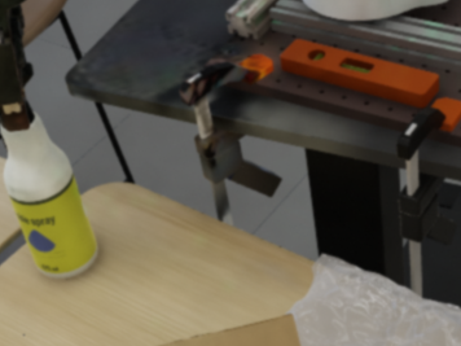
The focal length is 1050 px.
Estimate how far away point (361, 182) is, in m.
1.11
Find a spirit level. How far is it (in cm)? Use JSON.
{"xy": [337, 70], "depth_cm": 103.6}
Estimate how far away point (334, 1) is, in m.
1.07
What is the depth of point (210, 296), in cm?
106.1
